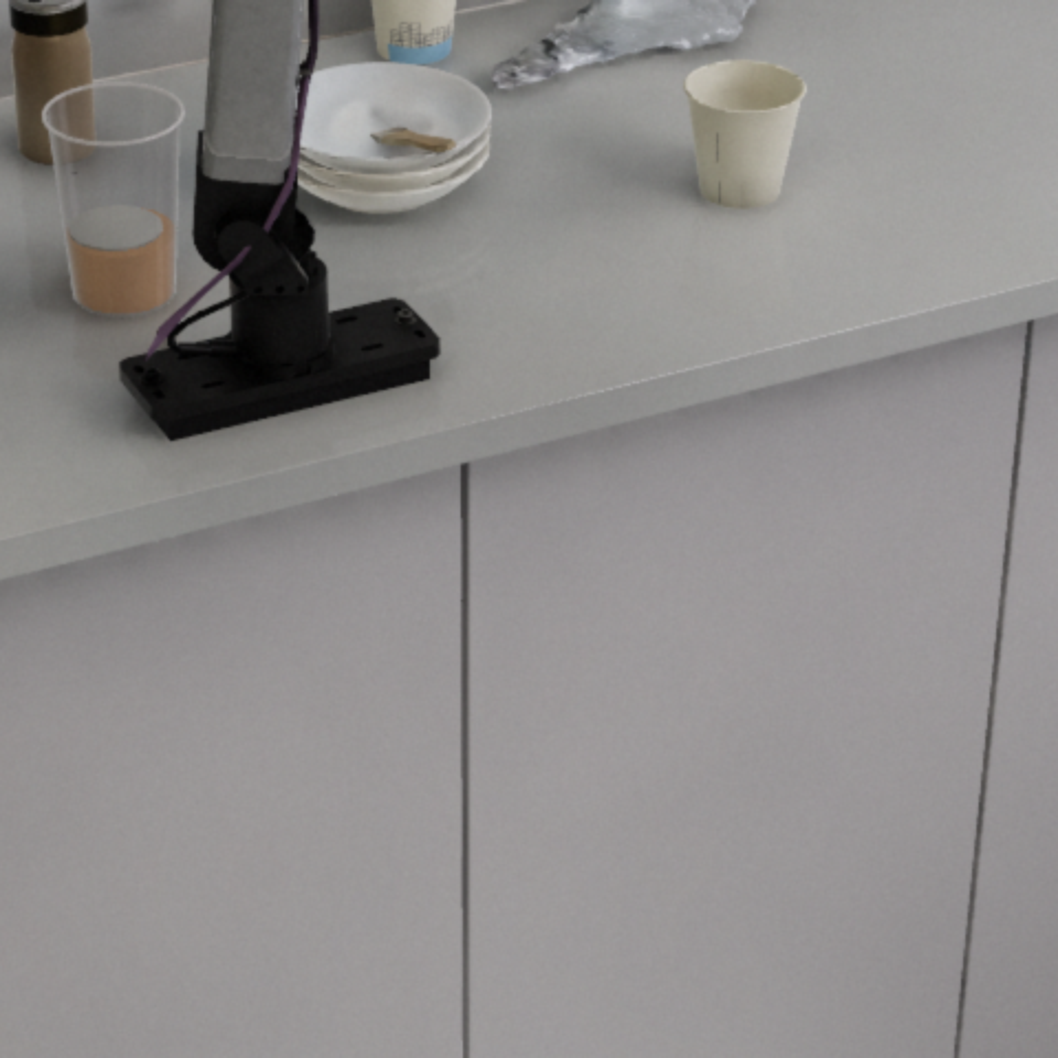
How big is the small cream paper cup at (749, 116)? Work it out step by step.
Actual span ≈ 10.7 cm
Edge pixels: (740, 59), (763, 204)
Apparent span = √((763 − 740)² + (204 − 59)²) = 147 px
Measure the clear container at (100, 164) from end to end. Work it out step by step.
Actual span ≈ 15.6 cm
Edge pixels: (113, 82), (113, 316)
Apparent span = 316 − 82 = 234 px
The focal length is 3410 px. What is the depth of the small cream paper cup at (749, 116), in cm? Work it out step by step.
Distance from the camera = focal length × actual span ÷ apparent span = 3410 × 10.7 ÷ 147 = 248.2 cm
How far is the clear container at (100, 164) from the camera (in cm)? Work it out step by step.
Distance from the camera = focal length × actual span ÷ apparent span = 3410 × 15.6 ÷ 234 = 227.3 cm
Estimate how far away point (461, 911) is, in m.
2.51
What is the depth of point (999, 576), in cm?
261.4
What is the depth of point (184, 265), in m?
2.34
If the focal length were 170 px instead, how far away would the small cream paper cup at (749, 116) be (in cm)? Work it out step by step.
Distance from the camera = focal length × actual span ÷ apparent span = 170 × 10.7 ÷ 147 = 12.4 cm
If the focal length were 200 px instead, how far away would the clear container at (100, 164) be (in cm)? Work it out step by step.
Distance from the camera = focal length × actual span ÷ apparent span = 200 × 15.6 ÷ 234 = 13.3 cm
